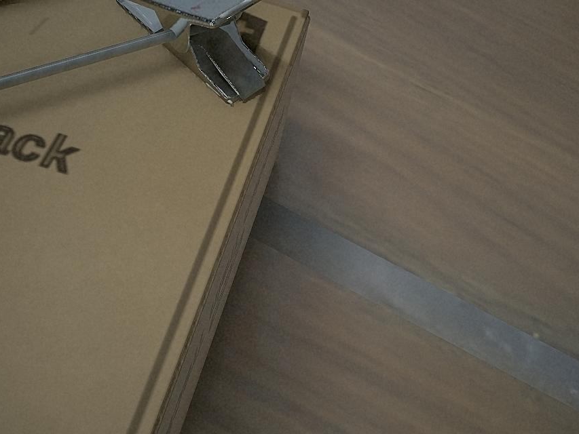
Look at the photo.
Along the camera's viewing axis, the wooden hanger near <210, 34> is 19.3cm out.
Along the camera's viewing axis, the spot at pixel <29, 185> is 16.7cm out.
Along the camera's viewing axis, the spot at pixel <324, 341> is 23.3cm out.
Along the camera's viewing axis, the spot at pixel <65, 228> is 16.2cm out.
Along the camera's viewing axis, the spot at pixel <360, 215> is 26.4cm out.
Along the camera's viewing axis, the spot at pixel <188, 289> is 15.9cm out.
